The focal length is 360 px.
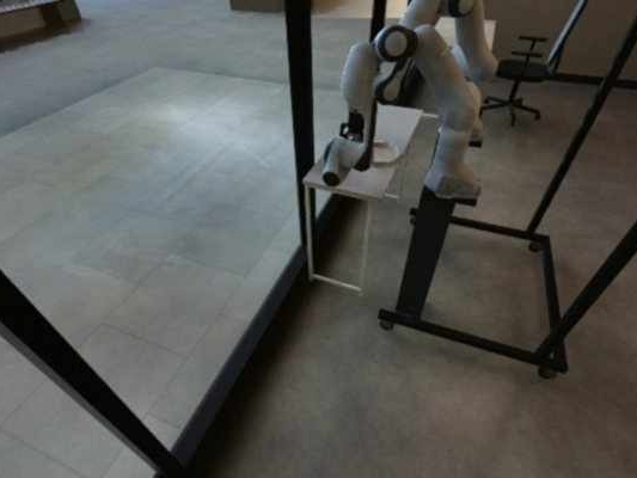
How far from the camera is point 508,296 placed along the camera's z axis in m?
2.073

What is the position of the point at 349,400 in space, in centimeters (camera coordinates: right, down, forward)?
(14.8, 75.3, 165.1)

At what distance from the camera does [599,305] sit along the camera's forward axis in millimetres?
2019

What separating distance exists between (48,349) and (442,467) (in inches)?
57.72

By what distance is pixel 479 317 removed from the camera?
6.477 feet

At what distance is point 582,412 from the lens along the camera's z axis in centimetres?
159.3

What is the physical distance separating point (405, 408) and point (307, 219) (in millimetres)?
1012

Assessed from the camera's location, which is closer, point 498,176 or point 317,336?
point 317,336

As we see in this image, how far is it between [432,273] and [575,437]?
2.975 ft

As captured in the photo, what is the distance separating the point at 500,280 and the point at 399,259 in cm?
61.1

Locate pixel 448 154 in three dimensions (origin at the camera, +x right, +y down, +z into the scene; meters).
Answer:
(0.490, -0.316, 1.326)

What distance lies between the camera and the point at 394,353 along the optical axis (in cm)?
182.4

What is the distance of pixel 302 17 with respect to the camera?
54.79 inches

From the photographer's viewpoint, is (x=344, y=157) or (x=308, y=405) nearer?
(x=344, y=157)

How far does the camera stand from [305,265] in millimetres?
2180

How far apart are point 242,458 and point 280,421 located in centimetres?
20.8

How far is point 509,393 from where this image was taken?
1662 millimetres

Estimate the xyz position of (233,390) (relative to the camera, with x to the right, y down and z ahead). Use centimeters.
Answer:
(-38.3, 68.8, 162.0)

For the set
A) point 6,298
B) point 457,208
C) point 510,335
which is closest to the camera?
point 6,298

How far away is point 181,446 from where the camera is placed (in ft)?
4.669

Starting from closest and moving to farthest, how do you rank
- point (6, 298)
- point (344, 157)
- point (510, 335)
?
point (6, 298) < point (344, 157) < point (510, 335)

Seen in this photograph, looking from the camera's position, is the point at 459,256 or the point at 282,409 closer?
the point at 282,409

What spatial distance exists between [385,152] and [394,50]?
0.783 metres
